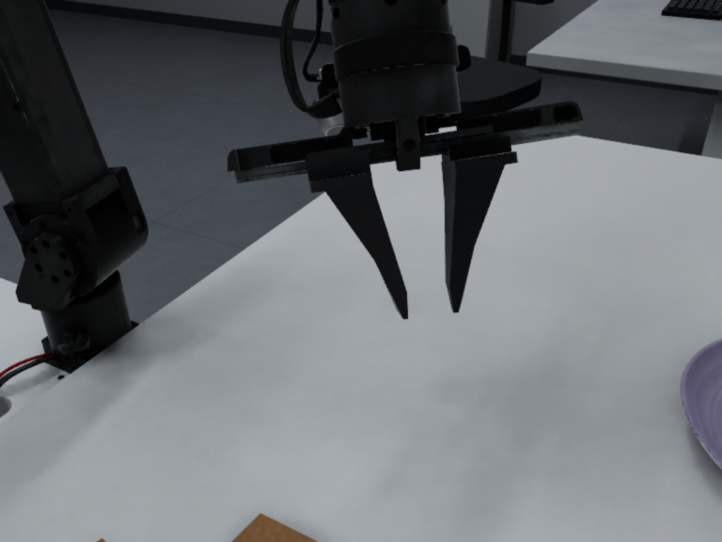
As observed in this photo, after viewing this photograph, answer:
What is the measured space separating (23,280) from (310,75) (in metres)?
0.26

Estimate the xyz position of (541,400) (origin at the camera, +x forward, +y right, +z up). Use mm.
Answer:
(467, 123, -88)

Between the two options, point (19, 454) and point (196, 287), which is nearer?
point (19, 454)

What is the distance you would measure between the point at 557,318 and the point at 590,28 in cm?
115.6

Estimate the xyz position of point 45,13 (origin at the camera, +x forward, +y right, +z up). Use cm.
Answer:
(42.4, -19.6, 16.0)

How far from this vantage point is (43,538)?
1.223 ft

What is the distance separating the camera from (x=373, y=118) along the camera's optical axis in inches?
12.30

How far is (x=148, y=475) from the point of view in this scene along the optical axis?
0.41 metres

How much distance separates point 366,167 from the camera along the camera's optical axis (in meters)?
0.32

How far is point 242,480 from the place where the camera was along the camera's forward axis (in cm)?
40.7

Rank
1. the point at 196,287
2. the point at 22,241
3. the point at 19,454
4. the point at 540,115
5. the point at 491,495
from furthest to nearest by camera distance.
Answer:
the point at 196,287, the point at 22,241, the point at 19,454, the point at 491,495, the point at 540,115

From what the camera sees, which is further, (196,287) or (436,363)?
(196,287)

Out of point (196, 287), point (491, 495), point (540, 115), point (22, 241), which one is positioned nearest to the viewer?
point (540, 115)

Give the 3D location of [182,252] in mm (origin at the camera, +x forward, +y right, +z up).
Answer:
(2157, -563, 58)

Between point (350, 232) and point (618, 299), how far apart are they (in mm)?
256

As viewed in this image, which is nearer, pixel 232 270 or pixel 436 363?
pixel 436 363

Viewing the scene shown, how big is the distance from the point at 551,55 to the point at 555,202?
0.68m

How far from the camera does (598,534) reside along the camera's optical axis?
0.38 m

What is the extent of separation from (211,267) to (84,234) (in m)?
1.65

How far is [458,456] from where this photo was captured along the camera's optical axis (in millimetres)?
423

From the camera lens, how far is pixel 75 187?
446 mm

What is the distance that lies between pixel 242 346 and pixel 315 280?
10.7 centimetres

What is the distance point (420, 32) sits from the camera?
0.990 feet
